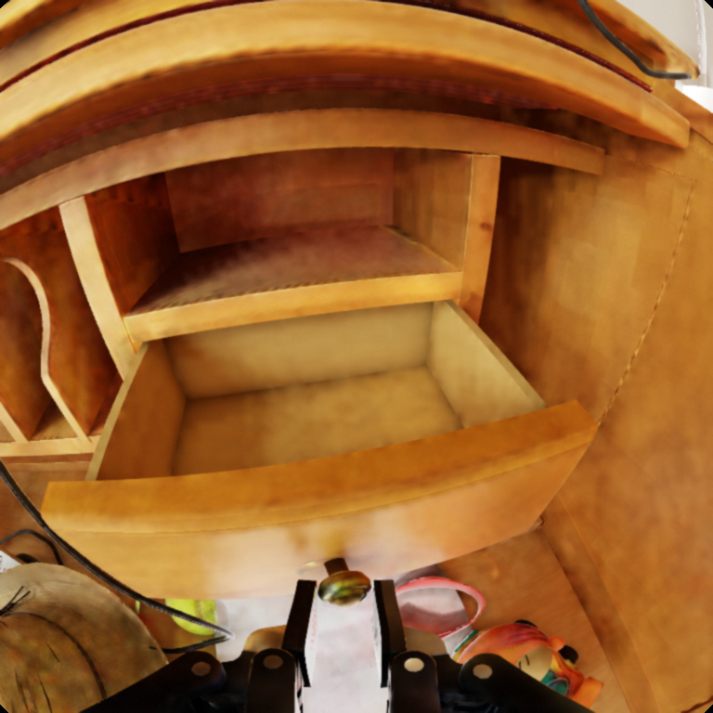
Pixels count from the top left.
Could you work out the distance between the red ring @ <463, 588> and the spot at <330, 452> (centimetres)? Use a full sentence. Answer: The direct distance between the red ring @ <463, 588> and the spot at <330, 452> works out to 17.8 centimetres.
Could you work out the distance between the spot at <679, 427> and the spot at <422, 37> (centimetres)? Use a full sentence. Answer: The direct distance between the spot at <679, 427> and the spot at <422, 37> works out to 23.7 centimetres.
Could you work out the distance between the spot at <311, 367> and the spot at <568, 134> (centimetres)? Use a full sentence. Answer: The direct distance between the spot at <311, 367> and the spot at <568, 134> works out to 26.3 centimetres.
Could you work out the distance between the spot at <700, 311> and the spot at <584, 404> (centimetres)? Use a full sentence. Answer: The direct distance between the spot at <700, 311> and the spot at <584, 404> works out to 12.3 centimetres.
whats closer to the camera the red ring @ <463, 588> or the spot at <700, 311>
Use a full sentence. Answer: Comparing how far the red ring @ <463, 588> and the spot at <700, 311> are from the camera, the nearer is the spot at <700, 311>.
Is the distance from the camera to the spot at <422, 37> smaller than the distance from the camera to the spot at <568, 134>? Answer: Yes.
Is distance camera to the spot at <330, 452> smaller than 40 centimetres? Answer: Yes.
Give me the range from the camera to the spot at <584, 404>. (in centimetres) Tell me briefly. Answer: The spot at <584, 404> sits 22.7 centimetres from the camera.
